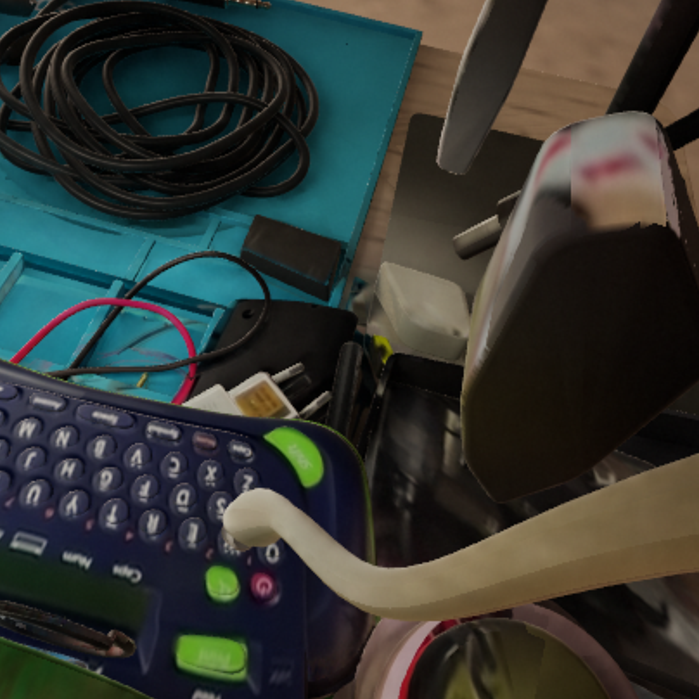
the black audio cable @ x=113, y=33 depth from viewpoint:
16.4 in
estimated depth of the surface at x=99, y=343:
11.5 in
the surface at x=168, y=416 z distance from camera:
7.7 in
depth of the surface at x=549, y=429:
4.9 in
